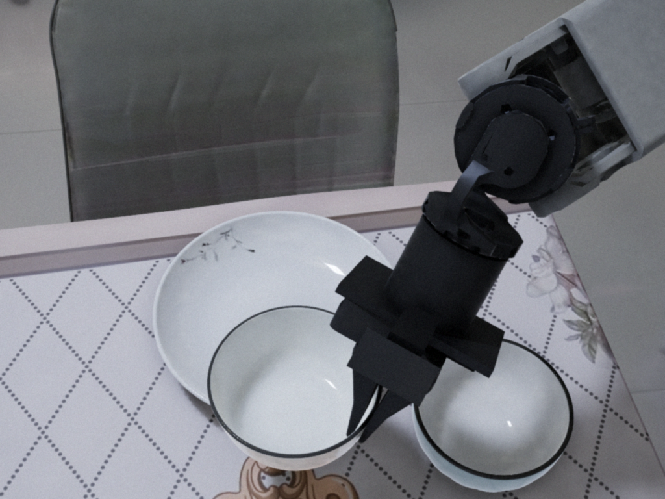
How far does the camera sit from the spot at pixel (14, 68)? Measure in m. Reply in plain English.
The range from the camera to the spot at pixel (14, 68) is 2.05 m.
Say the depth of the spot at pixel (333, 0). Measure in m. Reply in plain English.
Looking through the camera, the spot at pixel (333, 0) is about 0.96 m away.
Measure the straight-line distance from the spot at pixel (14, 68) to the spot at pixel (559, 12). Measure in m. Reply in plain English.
In the real scene, the spot at pixel (14, 68) and the spot at pixel (559, 12) are separated by 1.38 m, point to point.
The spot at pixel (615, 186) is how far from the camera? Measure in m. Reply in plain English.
Relative to the camera, the spot at pixel (615, 186) sits at a depth of 1.88 m.
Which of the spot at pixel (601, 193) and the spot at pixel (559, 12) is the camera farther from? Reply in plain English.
Checking the spot at pixel (601, 193) against the spot at pixel (559, 12), the farther from the camera turns out to be the spot at pixel (559, 12).
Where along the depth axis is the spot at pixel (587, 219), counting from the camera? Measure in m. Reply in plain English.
The spot at pixel (587, 219) is at a depth of 1.82 m.
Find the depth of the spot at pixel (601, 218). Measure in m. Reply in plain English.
The spot at pixel (601, 218) is at a depth of 1.82 m.
